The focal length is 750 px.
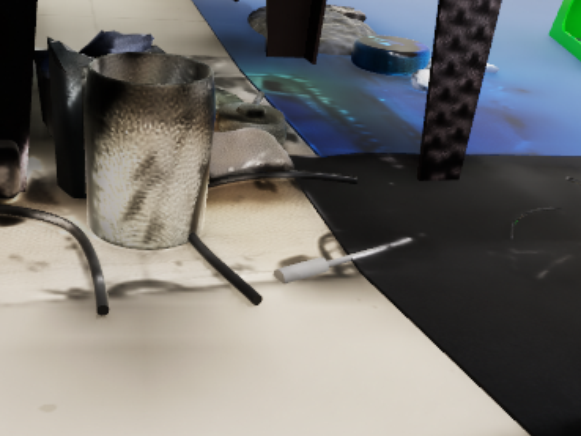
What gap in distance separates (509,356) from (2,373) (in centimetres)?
31.3

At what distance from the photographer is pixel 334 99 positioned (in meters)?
0.967

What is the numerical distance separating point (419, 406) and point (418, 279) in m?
0.146

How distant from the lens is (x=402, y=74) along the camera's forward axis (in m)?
1.103

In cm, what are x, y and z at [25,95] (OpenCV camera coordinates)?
(-21.6, -10.0, 59.2)

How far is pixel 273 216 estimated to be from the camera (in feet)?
2.112

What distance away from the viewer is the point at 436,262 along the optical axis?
598 mm

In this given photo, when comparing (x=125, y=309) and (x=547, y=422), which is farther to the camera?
(x=125, y=309)

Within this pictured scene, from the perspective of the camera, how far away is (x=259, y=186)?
0.698 meters

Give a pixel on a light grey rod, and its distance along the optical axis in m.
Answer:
(307,269), 0.556 m

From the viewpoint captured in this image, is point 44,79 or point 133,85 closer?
point 133,85

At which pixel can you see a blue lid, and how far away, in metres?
(408, 60), 1.094 metres

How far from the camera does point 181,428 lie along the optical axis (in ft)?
1.294

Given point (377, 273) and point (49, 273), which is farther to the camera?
point (377, 273)

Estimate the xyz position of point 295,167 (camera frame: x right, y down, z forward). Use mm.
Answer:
(4, -50, 743)

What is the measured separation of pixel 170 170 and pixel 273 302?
12.0 cm

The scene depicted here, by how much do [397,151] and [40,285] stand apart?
44.2cm

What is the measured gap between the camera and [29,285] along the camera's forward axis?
0.498m

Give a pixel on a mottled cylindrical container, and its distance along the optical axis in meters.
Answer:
(161, 129), 0.517 meters

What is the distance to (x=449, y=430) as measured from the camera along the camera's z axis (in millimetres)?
424
